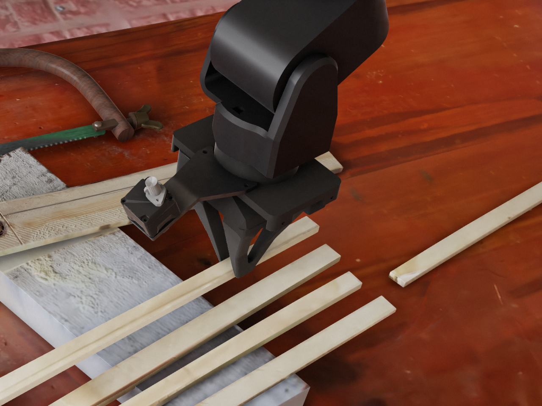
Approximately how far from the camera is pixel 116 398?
0.838 meters

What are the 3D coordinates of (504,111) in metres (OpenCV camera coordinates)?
(0.217, -0.085, 1.192)

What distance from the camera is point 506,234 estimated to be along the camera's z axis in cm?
107.4

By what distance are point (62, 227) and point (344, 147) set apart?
0.292m

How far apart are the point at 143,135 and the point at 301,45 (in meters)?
0.333

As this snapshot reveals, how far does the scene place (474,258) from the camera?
1047 millimetres

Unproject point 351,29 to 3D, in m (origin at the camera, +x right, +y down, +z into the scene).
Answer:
(0.049, -0.106, 0.785)

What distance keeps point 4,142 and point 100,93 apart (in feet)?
0.298

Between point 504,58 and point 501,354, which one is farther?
point 504,58

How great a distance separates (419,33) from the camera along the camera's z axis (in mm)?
1253

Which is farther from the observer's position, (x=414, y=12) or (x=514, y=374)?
(x=414, y=12)

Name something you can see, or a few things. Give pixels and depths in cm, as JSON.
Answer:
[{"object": "wing nut", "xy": [142, 111], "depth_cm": 107.0}, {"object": "wooden strip", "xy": [121, 323], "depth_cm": 84.7}, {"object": "green grey saw blade", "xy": [49, 142], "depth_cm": 102.2}]

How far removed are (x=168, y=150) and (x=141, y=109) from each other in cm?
4.3

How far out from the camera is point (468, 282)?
3.366ft

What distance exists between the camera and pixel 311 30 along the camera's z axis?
765mm

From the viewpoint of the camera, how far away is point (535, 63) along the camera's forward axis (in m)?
1.257

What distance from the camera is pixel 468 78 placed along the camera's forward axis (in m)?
1.216

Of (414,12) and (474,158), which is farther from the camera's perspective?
(414,12)
